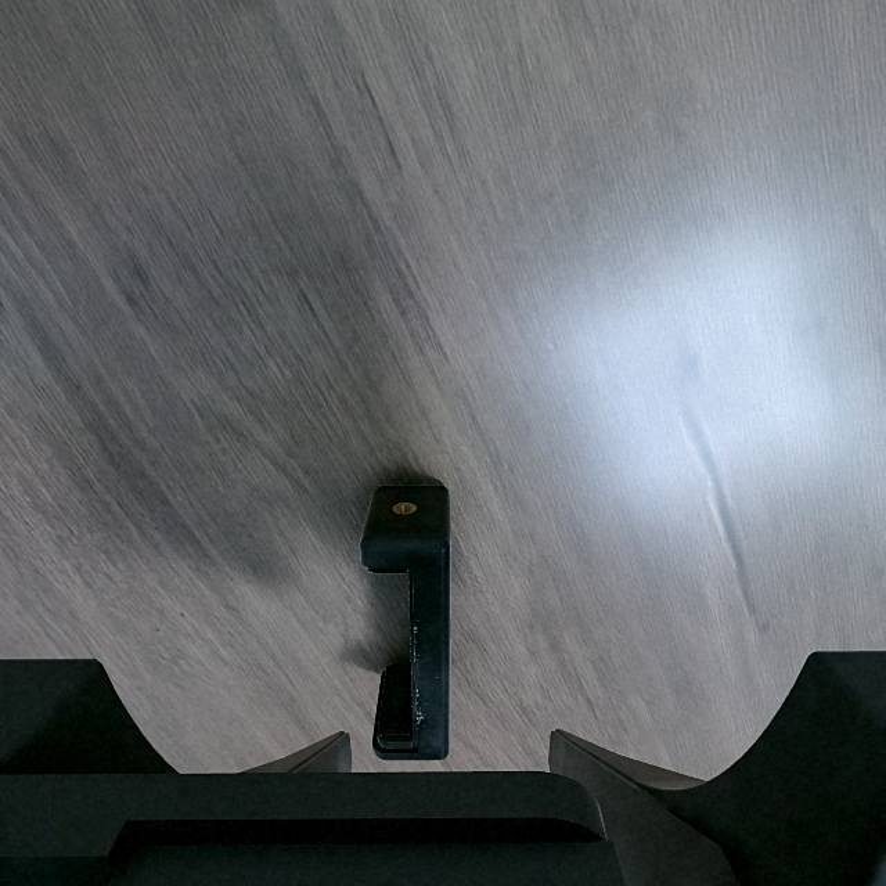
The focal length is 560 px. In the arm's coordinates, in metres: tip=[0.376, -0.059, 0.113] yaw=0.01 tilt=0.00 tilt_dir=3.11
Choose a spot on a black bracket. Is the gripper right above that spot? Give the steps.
Black bracket: at (398, 523)
Where the gripper would land: (449, 680)
Offset right in the picture ≈ -0.014 m
Offset up in the picture ≈ 0.049 m
Picture right, in the arm's axes = (cos(yaw), sin(yaw)) = (cos(0.01), sin(0.01)) = (1.000, 0.010)
Picture up, in the arm's axes = (-sin(yaw), cos(yaw)) = (-0.010, 1.000)
Move = offset right × picture right + offset up × picture up = -0.014 × (1.000, 0.010) + 0.049 × (-0.010, 1.000) = (-0.014, 0.049) m
Target = tip + move = (0.376, -0.059) + (-0.014, 0.049) = (0.362, -0.010) m
Distance to move = √((-0.014)² + 0.049²) = 0.051 m
Lined up (within 0.02 m)? 0.051 ≥ 0.02, so no
